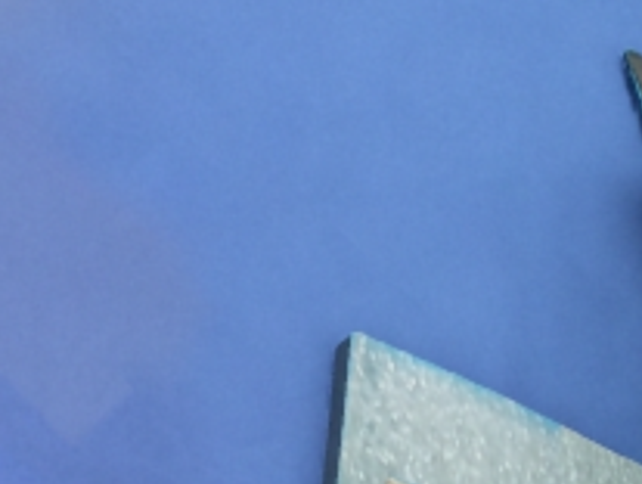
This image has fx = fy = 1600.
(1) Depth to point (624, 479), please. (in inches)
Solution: 14.7 inches
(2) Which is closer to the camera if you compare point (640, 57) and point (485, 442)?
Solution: Point (485, 442)
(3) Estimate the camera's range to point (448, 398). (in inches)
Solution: 14.0 inches
